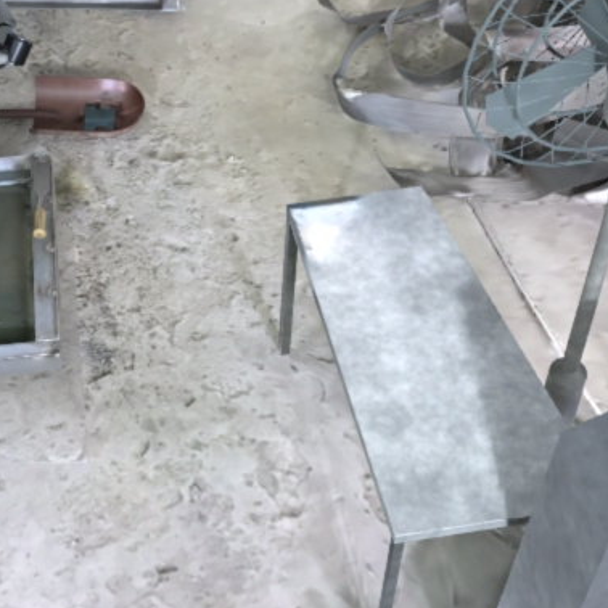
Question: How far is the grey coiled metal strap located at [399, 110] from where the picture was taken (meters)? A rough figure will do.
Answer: The grey coiled metal strap located at [399, 110] lies at roughly 4.6 m from the camera.

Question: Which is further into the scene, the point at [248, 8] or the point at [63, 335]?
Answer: Between the point at [248, 8] and the point at [63, 335], the greater distance from the camera belongs to the point at [248, 8].

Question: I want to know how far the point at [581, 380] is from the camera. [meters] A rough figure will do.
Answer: Looking through the camera, the point at [581, 380] is about 3.6 m away.

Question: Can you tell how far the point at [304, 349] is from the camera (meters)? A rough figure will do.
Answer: The photo places the point at [304, 349] at a depth of 4.2 m.

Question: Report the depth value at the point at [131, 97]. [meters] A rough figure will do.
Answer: Seen from the camera, the point at [131, 97] lies at a depth of 4.7 m.

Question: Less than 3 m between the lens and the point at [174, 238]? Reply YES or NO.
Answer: NO

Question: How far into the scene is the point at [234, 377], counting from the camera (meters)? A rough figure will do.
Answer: The camera is separated from the point at [234, 377] by 4.1 m.

